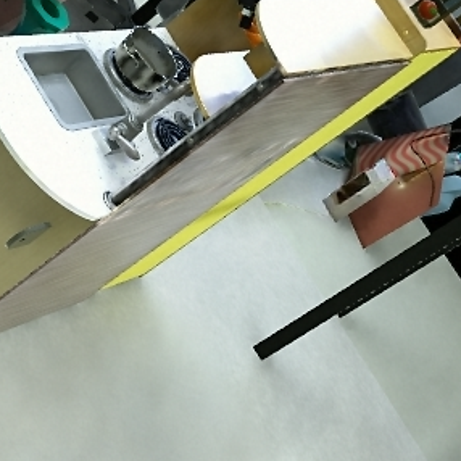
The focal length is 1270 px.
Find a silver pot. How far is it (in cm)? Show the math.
Location: (152, 60)
Opposite edges: (124, 39), (166, 82)
Size in pixels = √((166 - 124)² + (82 - 39)²) = 60 px
True size ≈ 11.9 cm
Depth = focal length × true size / size in pixels = 1270 × 11.9 / 60 = 251.9 cm
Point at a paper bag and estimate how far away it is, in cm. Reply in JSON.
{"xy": [415, 181], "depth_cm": 425.1}
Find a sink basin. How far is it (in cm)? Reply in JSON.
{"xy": [78, 84], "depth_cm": 252.4}
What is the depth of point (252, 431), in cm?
323.0
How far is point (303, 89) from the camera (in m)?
2.158
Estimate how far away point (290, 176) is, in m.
4.253
